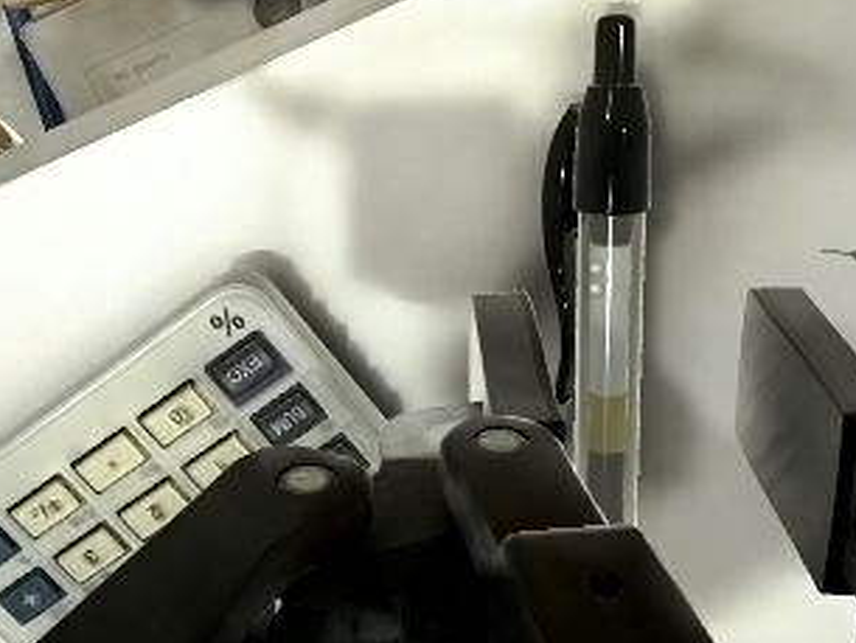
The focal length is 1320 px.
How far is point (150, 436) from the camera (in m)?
0.20
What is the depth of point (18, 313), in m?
0.20
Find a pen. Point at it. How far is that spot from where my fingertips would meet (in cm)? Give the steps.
Where the fingertips would meet: pixel (630, 357), depth ≈ 17.0 cm
Pen: pixel (602, 360), depth ≈ 19.1 cm
Ahead = object depth - fingertip depth = 19.1 - 17.0 = 2.1 cm
Right of the fingertips ≈ 0.0 cm
Down from the fingertips ≈ 0.1 cm
Straight-line distance = √(ahead² + right² + down²) = √(2.1² + 0.0² + 0.1²) = 2.1 cm
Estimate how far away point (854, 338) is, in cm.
20.7
